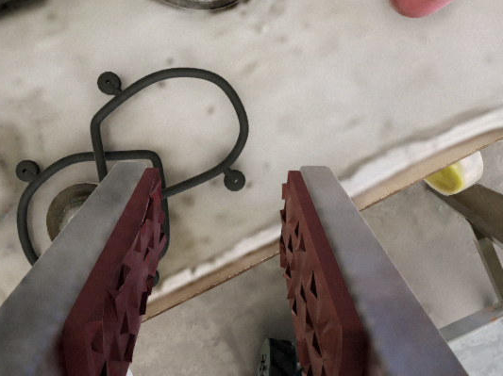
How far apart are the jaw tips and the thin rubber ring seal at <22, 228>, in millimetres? 64 millimetres
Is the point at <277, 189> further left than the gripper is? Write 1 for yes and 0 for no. 0
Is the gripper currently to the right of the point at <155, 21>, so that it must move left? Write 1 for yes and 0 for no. 1
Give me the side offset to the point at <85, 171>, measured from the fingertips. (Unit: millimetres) 38 millimetres to the left
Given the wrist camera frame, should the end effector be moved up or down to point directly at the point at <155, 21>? Up
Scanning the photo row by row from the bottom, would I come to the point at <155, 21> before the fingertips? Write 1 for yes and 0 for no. 0
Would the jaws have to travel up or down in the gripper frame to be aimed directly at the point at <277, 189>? Down
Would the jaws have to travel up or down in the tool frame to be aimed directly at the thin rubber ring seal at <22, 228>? Down
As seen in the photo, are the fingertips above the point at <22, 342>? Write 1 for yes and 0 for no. 1
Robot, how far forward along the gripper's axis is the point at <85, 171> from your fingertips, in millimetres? 36 millimetres
